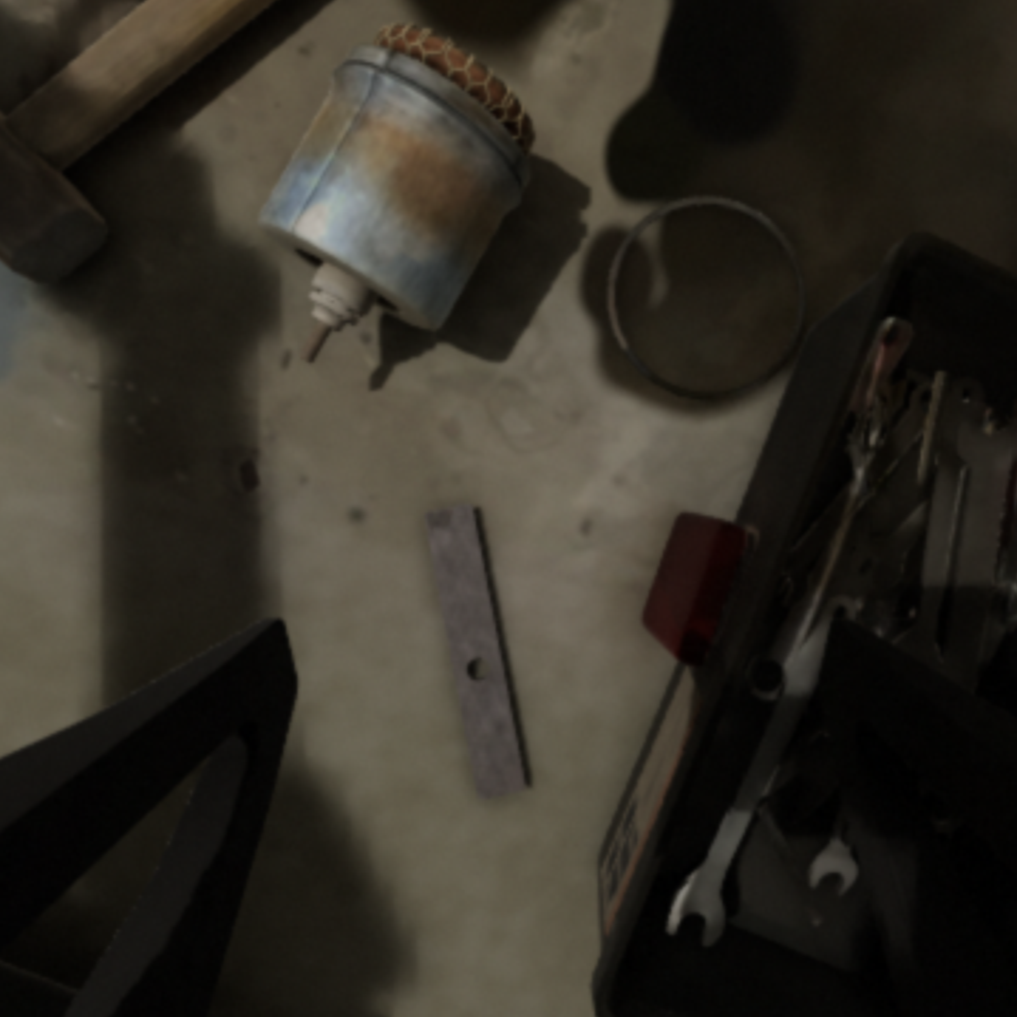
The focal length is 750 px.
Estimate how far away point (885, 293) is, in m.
0.294
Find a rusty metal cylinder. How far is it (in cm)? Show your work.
Position in the image: (364, 219)
Opposite edges: (311, 362), (468, 54)
Span in pixels = sqrt((468 - 311)^2 + (362 - 54)^2) = 346 px
Real span: about 14.3 cm
Distance from the camera = focal length * real span / span in pixels = 750 * 14.3 / 346 = 31.0 cm
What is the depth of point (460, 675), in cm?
37.1
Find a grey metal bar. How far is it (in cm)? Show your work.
Position in the image: (488, 740)
Opposite edges: (447, 507), (502, 795)
Span in pixels = sqrt((502 - 447)^2 + (795 - 507)^2) = 293 px
Real span: about 14.4 cm
Distance from the camera = focal length * real span / span in pixels = 750 * 14.4 / 293 = 36.9 cm
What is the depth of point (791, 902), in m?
0.387
